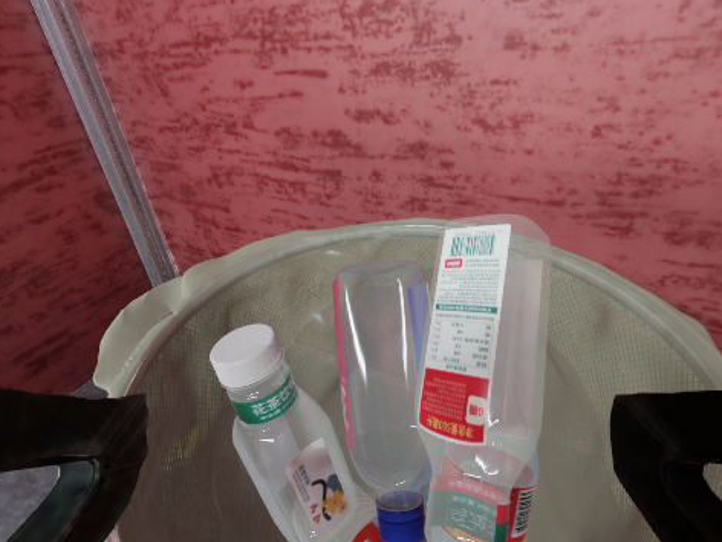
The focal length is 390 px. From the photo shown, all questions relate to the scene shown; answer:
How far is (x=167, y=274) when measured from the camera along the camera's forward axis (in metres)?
0.69

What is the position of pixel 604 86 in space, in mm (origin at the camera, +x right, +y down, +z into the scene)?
(171, -130, 274)

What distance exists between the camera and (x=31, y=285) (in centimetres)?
53.8

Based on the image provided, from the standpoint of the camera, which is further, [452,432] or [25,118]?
[25,118]

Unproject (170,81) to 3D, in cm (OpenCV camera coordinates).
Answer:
(-23.4, -23.2, 47.3)

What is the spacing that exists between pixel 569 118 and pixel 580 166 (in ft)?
0.13

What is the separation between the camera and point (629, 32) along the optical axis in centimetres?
25.3

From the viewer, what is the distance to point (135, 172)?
1.977 feet

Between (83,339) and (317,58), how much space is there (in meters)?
0.56

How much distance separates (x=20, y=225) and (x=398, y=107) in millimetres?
518

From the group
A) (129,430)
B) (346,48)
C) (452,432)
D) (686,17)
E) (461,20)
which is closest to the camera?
(129,430)

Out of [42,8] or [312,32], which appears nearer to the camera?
[312,32]

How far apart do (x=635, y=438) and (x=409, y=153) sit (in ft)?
1.08

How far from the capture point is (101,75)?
1.752ft

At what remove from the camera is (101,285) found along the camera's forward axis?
2.053ft

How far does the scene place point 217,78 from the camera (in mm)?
434

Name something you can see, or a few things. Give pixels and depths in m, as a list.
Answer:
- clear plastic bottle (297, 447): 0.242 m

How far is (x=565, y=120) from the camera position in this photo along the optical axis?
0.972 ft
